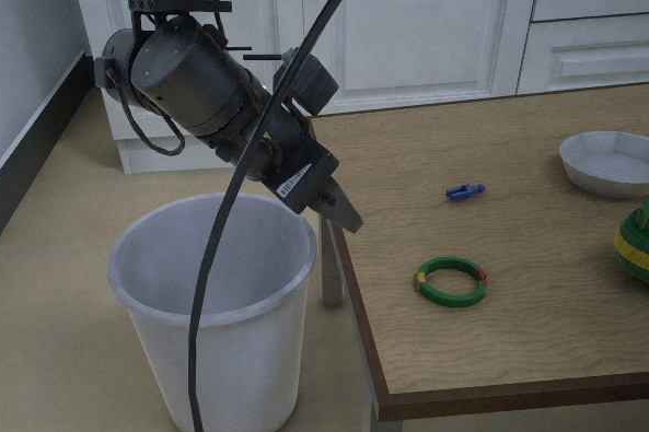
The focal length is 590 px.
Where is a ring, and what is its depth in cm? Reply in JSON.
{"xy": [443, 298], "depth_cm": 45.5}
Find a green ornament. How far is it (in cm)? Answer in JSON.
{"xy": [640, 252], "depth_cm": 43.3}
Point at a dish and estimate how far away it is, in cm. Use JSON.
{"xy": [593, 158], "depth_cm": 59.8}
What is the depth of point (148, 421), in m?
0.76
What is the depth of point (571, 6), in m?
1.02
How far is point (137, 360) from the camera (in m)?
0.85
